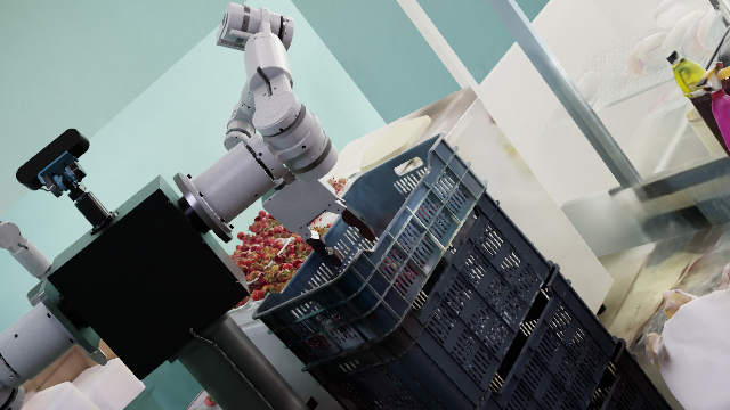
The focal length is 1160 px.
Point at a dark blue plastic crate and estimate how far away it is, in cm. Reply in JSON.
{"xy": [350, 298], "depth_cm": 260.8}
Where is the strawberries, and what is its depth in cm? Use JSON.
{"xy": [273, 247], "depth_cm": 333.8}
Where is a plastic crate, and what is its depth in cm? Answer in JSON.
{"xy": [436, 384], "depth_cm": 268.6}
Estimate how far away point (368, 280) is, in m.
2.638
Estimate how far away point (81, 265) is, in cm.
226.0
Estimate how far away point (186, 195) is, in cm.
228.2
